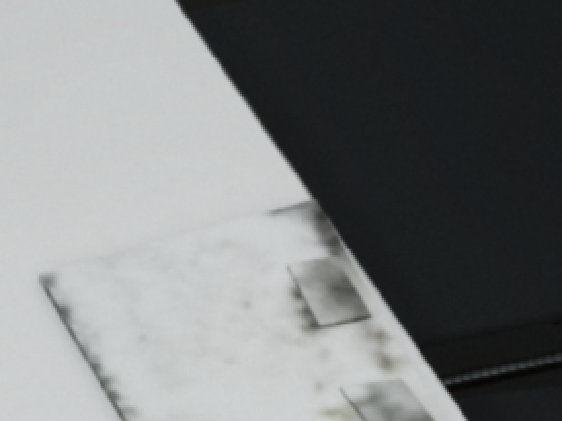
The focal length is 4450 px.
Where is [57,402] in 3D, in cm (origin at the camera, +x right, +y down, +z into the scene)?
(-14.6, 12.5, 290.7)

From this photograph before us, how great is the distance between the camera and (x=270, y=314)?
2.968 metres

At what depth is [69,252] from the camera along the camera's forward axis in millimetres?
3011

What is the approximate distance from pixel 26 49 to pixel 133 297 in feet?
0.874

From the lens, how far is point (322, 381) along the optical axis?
2.926 m

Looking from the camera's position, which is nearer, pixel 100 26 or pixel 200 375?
pixel 200 375

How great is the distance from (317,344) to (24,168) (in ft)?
0.855

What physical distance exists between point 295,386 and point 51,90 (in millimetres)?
335

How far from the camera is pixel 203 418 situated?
2.895 metres

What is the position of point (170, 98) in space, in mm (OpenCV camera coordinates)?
(-77, -79, 3130)

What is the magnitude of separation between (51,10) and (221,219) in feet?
0.798

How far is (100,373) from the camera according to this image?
2919mm

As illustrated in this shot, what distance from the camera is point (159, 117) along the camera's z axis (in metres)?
3.115

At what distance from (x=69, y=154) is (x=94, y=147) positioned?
0.064 ft

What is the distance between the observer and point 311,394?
114.81 inches

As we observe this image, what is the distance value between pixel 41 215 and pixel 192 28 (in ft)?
0.737

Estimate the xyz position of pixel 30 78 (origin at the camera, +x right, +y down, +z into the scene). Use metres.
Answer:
(-0.176, -0.093, 3.136)

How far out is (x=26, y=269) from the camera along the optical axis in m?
2.996

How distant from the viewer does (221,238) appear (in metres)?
3.018
